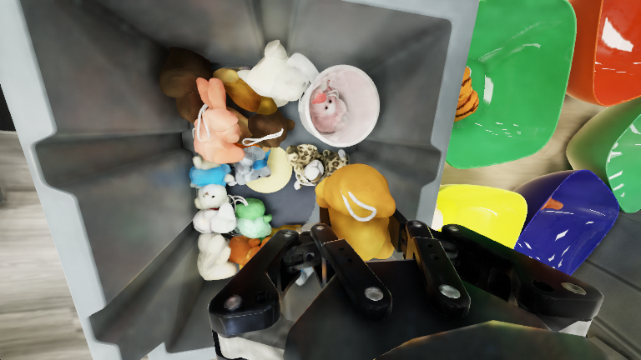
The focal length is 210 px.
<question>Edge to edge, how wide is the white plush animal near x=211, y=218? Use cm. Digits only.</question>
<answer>3</answer>
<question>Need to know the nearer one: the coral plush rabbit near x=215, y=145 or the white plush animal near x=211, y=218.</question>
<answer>coral plush rabbit</answer>
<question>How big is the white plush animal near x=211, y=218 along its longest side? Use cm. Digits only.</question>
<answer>5</answer>
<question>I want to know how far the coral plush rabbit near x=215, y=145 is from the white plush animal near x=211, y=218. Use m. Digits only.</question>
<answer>0.12</answer>
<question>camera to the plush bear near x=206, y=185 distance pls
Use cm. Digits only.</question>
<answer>26</answer>
